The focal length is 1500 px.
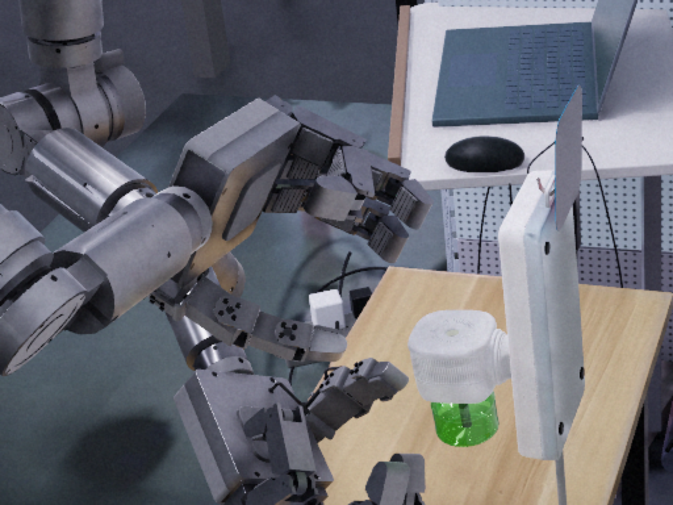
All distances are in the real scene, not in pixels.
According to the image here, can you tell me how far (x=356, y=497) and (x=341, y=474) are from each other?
3.7 centimetres

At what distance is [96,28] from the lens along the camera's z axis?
1.418 meters

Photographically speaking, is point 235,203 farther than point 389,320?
No

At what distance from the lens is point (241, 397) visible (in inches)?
45.21

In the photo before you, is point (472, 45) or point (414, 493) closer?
point (414, 493)

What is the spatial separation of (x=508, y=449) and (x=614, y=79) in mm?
841

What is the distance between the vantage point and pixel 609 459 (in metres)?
1.298

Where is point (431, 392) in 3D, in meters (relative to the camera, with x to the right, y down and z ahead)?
(0.065, 0.095, 1.015)

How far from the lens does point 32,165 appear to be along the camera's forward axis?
136.9 cm

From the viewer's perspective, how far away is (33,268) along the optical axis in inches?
30.85

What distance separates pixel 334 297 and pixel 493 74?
2.510 feet

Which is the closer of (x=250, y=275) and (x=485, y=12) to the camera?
(x=485, y=12)

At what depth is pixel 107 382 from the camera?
8.923ft

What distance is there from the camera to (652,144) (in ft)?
6.070

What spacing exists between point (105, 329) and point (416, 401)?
156.3 centimetres

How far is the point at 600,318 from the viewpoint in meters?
1.488

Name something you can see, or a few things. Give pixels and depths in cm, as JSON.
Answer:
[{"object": "white mosquito repellent heater", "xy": [477, 334], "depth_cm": 100.5}, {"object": "power strip cable", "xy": [561, 499], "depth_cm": 107.5}, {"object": "laptop", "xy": [471, 87], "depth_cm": 202.4}, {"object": "mouse", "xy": [484, 161], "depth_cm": 182.1}, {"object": "thin rounded square plate", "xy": [568, 175], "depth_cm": 93.3}, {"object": "white power strip", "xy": [536, 274], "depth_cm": 93.5}]

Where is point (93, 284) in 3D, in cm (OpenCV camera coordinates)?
(-13.0, 1.7, 80.5)
